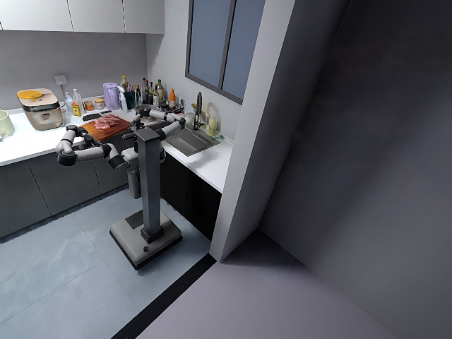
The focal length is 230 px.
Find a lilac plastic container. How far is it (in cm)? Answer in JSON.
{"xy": [113, 99], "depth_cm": 238.6}
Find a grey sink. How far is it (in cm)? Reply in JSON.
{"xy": [192, 144], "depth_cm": 251.5}
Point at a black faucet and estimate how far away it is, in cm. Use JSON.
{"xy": [200, 99], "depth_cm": 206.1}
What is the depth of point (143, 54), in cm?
269.6
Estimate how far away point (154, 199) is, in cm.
170.1
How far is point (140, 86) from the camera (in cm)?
288.1
